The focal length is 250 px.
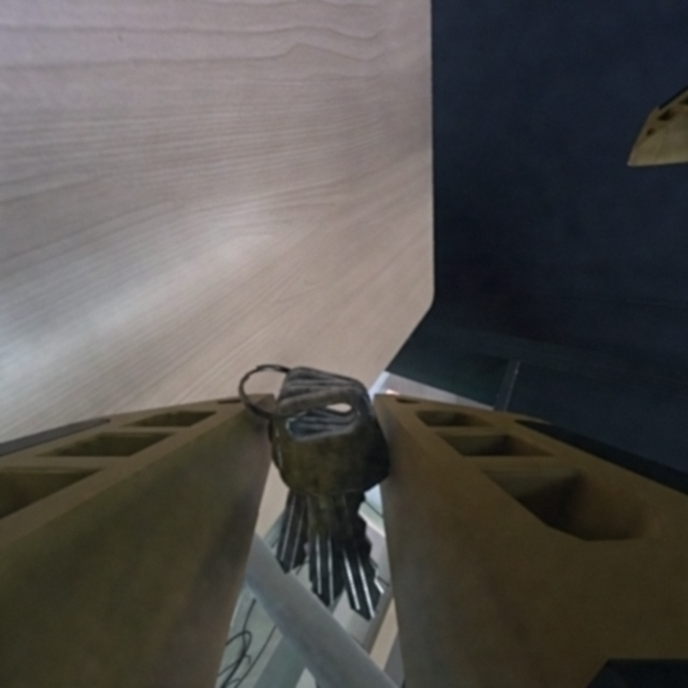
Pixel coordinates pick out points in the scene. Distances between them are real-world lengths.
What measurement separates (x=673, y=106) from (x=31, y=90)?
0.404 meters

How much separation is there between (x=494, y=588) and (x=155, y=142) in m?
0.206

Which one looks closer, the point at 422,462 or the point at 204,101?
the point at 422,462

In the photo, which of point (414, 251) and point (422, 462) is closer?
point (422, 462)

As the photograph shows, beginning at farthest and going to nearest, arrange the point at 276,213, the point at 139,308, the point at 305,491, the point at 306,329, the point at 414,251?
the point at 414,251, the point at 306,329, the point at 276,213, the point at 139,308, the point at 305,491

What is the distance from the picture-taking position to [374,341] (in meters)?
0.385

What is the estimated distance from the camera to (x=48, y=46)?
0.340 feet

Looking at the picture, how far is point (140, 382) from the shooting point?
6.13 inches

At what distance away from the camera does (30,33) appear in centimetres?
10.0

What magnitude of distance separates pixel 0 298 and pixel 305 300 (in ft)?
0.596

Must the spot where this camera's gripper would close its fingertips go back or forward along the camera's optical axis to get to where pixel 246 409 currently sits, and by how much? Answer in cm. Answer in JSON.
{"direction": "back", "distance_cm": 2.1}

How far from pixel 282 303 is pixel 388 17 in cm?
30.7

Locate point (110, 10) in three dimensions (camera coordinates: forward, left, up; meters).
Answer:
(0.114, 0.106, 0.151)

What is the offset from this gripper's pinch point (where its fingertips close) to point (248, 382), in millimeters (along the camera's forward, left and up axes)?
(145, 77, -13)

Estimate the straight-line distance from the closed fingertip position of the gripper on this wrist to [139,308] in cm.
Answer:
14.1

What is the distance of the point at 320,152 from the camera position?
22.4 cm

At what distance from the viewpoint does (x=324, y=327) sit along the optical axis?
11.15 inches

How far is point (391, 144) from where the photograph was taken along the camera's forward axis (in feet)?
0.995

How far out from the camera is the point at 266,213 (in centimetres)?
19.6

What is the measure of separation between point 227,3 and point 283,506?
1.379 feet

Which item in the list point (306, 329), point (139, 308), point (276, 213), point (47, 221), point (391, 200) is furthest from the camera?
point (391, 200)

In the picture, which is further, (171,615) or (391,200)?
(391,200)

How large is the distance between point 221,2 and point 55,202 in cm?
14.9

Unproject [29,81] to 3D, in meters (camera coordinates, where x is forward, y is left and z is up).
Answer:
(0.102, 0.127, 0.106)

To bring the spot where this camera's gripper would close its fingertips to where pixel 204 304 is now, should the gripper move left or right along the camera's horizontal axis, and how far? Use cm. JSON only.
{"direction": "left", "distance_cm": 9.1}

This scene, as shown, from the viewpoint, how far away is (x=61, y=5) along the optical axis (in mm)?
104

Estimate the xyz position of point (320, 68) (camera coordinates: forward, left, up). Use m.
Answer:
(0.205, 0.019, 0.224)
